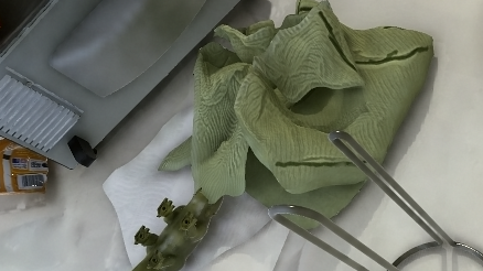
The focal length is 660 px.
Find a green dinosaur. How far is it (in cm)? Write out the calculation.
Pixel: (161, 253)
Opposite edges: (142, 225), (188, 256)
Size in pixels = sqrt((188 - 142)^2 + (256 - 225)^2) = 55 px
Actual size ≈ 6.2 cm
Distance from the camera = focal length * actual size / size in pixels = 660 * 6.2 / 55 = 74.4 cm
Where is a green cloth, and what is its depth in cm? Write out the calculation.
Pixel: (260, 128)
Opposite edges: (262, 203), (332, 10)
Size in pixels = sqrt((332 - 262)^2 + (203 - 10)^2) = 205 px
Actual size ≈ 21.2 cm
Distance from the camera = focal length * actual size / size in pixels = 660 * 21.2 / 205 = 68.3 cm
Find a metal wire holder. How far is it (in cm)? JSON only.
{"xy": [275, 215], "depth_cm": 38.2}
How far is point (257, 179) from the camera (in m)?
0.729
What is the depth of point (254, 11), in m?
0.833
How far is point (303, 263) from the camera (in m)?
0.685
